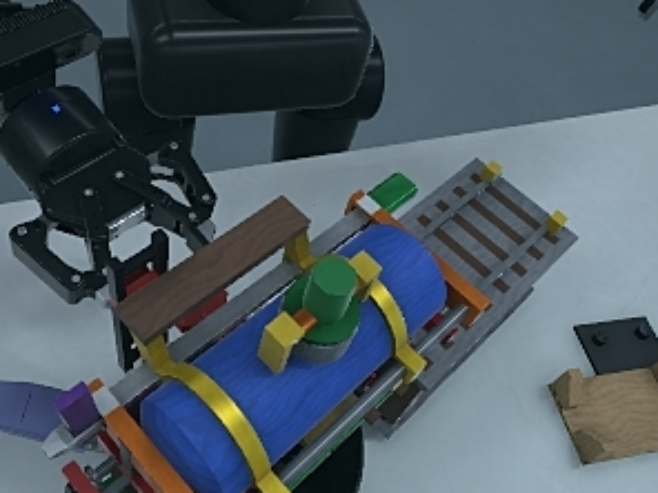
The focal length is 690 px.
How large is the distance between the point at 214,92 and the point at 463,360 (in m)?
0.40

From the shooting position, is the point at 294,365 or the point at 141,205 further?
the point at 141,205

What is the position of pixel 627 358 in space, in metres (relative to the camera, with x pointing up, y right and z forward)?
(-0.105, 0.278, 0.665)

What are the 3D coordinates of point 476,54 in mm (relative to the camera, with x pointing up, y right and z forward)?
(589, 448, 2123)

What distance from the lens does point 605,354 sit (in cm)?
66.3

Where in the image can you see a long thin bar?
[201,340]

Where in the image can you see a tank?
(281, 385)

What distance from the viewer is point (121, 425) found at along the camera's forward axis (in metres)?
0.33

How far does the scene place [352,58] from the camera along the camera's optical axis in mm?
780

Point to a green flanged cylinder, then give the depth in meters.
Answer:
[318,296], 0.311 meters

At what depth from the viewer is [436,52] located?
6.863 ft

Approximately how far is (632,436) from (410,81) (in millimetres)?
1518

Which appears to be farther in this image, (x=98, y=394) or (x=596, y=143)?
(x=596, y=143)

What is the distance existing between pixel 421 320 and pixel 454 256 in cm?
17.6

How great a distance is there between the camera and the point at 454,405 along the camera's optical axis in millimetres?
608

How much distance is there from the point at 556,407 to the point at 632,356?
0.329ft

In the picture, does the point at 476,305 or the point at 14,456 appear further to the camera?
the point at 14,456

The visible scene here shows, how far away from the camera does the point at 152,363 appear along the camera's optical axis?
34.3 centimetres

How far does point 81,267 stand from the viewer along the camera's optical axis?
608 millimetres

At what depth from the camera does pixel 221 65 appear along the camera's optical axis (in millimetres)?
728
